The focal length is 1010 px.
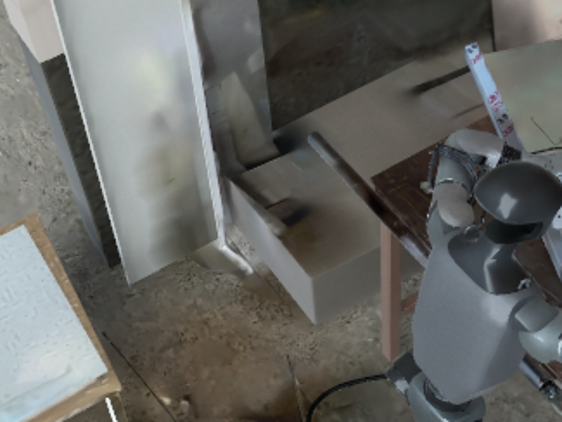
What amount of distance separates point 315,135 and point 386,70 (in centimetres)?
93.9

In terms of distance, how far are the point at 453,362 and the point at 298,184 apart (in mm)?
1297

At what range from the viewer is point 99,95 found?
2.610 metres

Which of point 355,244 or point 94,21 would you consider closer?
point 94,21

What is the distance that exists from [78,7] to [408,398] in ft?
3.954

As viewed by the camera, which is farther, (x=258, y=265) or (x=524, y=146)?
(x=258, y=265)

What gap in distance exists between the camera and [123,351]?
9.816 feet

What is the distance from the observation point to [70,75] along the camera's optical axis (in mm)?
2606

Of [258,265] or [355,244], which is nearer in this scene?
[355,244]

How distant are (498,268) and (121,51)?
4.149ft

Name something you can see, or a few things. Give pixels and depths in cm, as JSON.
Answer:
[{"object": "tall metal sheet", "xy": [128, 61], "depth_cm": 259.3}, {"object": "round metal bar", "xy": [360, 184], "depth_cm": 233.6}]

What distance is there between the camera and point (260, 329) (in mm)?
2991

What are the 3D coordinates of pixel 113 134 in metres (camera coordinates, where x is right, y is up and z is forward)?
(-0.457, 0.210, 2.716)

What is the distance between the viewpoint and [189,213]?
3076 mm

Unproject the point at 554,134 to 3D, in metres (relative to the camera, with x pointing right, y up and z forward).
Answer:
(0.639, 0.181, 2.382)

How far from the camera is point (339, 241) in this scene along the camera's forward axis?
288.0 centimetres

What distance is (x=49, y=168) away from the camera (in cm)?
350.9

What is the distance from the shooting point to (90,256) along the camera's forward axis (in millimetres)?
3235
